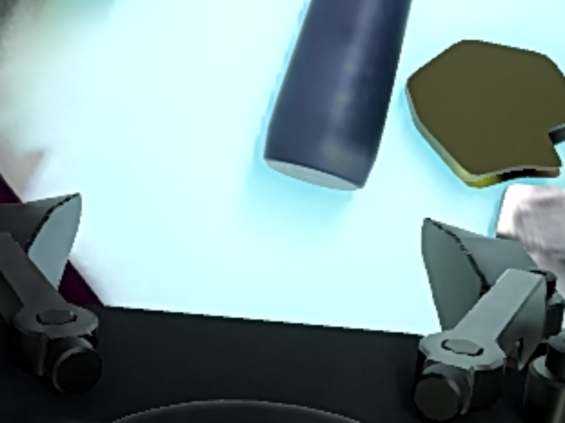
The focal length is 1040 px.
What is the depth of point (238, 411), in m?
0.10
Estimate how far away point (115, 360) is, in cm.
13.6
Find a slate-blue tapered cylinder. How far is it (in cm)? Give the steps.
Pixel: (356, 69)
Endpoints: (298, 35), (399, 60)
Size in the image = √((399 - 298)² + (60 - 35)²) = 104 px
Actual size ≈ 4.0 cm
Distance from the camera = focal length × actual size / size in the image = 1040 × 4.0 / 104 = 40.0 cm
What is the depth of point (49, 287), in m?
0.14
